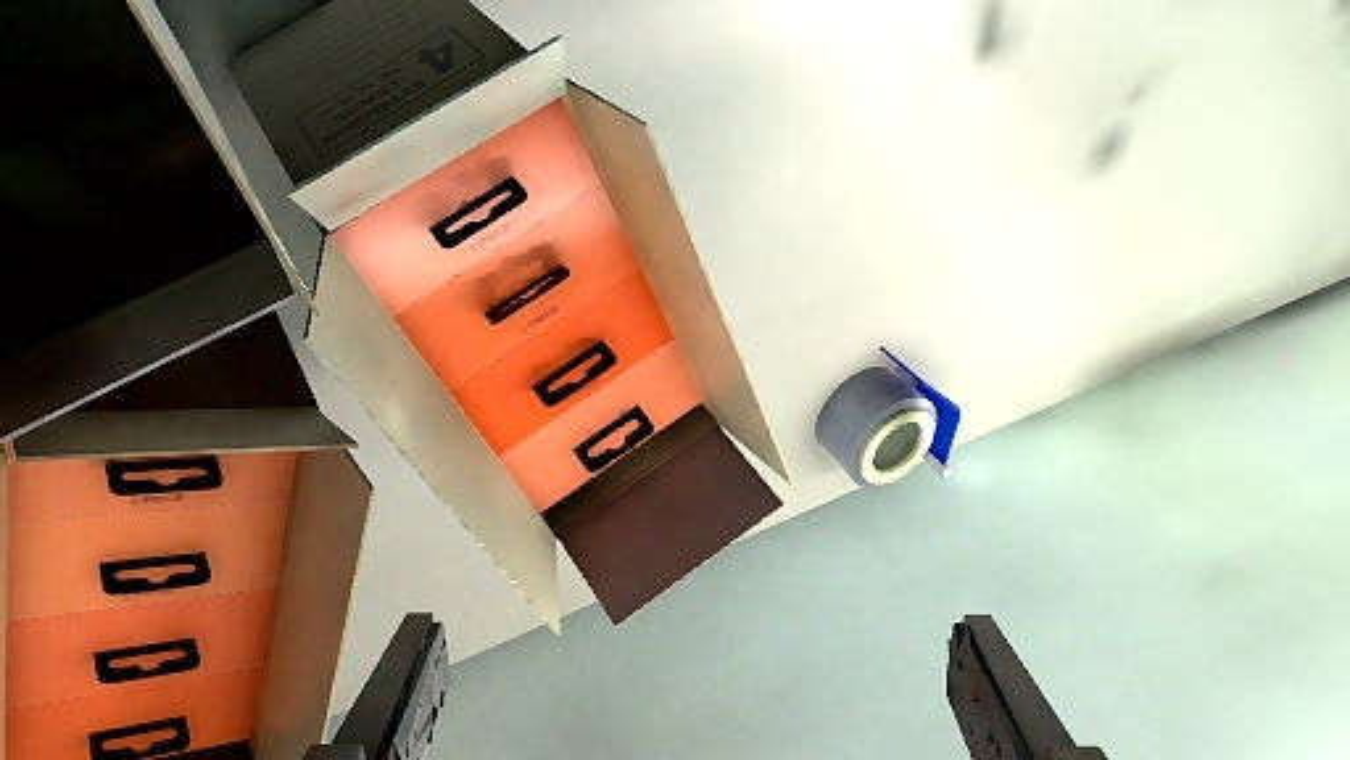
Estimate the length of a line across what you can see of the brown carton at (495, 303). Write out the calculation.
Actual span ≈ 15.0 cm
Edge pixels: (330, 371), (690, 225)
Span in pixels = √((690 - 330)² + (371 - 225)²) = 388 px
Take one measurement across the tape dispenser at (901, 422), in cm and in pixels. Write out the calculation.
Actual span ≈ 10.9 cm
Edge pixels: (849, 476), (937, 387)
Span in pixels = √((937 - 849)² + (476 - 387)²) = 125 px
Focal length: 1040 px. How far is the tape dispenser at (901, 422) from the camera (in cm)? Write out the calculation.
Depth = focal length · actual span / span in pixels = 1040 · 10.9 / 125 = 90.7 cm
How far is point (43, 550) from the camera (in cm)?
42.3
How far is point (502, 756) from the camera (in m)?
0.81
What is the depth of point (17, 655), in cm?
44.4
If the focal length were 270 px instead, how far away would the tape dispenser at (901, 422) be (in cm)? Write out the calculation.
Depth = focal length · actual span / span in pixels = 270 · 10.9 / 125 = 23.5 cm
